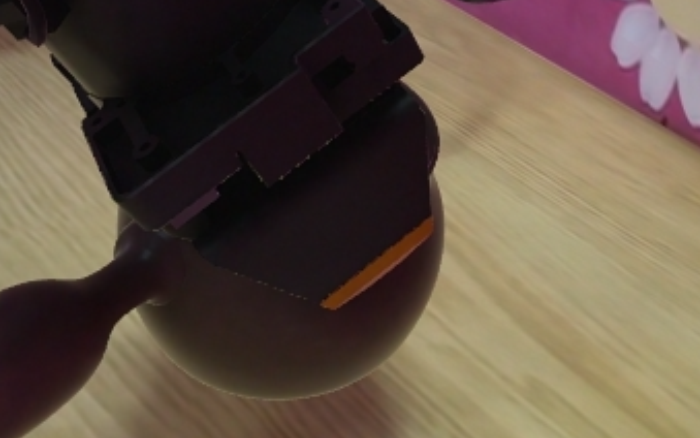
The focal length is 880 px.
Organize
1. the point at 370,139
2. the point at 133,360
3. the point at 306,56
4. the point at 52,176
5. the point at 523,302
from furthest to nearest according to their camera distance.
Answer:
the point at 52,176 → the point at 523,302 → the point at 133,360 → the point at 370,139 → the point at 306,56

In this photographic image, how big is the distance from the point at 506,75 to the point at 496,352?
256 mm

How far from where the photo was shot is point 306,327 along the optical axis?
26.4 cm

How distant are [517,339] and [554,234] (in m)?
0.084

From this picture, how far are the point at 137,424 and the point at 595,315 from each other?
0.704 feet

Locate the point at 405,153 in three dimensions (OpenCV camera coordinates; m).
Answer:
(0.013, -0.016, 0.210)

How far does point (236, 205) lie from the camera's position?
20.6 centimetres

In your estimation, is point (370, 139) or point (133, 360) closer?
point (370, 139)

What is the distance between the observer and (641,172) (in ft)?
1.725

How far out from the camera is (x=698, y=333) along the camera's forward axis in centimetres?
42.4

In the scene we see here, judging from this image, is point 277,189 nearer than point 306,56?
No

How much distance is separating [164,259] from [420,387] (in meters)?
0.160

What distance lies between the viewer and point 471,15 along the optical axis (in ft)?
2.179

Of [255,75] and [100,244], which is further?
[100,244]

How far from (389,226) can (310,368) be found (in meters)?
0.073

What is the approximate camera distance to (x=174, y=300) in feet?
0.875

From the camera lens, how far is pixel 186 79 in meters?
0.182

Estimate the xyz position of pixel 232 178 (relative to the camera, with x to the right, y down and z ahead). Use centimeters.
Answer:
(-2.7, -1.0, 20.9)

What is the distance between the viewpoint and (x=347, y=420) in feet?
1.203

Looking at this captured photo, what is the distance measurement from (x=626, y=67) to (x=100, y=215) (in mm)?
354

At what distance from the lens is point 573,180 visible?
0.511m

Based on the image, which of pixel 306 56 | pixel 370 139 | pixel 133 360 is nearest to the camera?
pixel 306 56

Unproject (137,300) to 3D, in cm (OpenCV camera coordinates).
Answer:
(-5.8, 2.2, 25.4)
